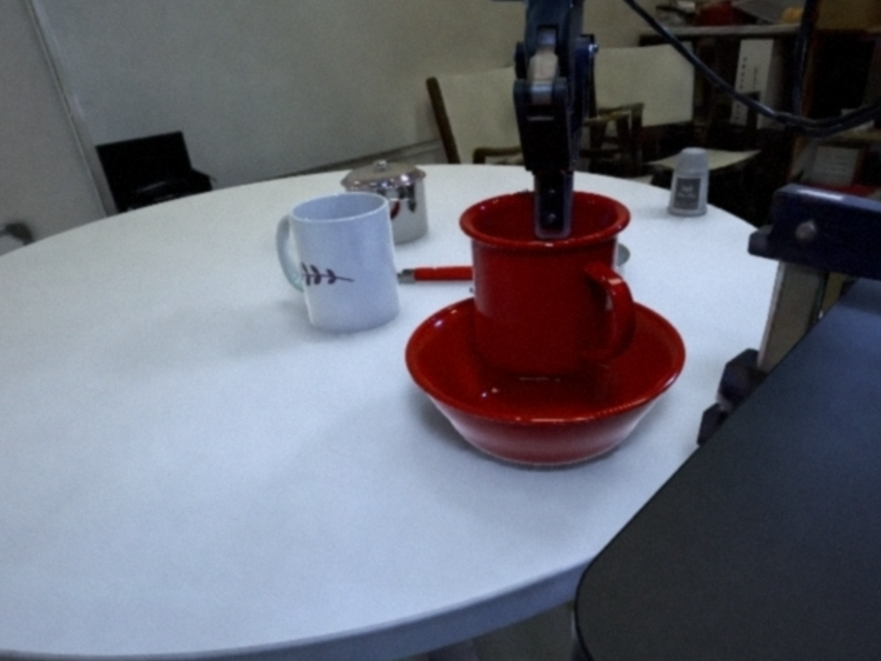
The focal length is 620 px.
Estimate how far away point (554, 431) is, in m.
0.312
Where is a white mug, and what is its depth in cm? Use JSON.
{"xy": [330, 235], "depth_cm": 48.0}
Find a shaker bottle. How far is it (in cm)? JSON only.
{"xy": [683, 189], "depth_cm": 71.5}
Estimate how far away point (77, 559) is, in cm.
32.1
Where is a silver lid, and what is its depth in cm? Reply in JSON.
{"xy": [383, 173], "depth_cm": 68.0}
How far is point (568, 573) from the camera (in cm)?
29.8
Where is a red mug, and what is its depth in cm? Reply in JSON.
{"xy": [574, 311], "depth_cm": 32.7}
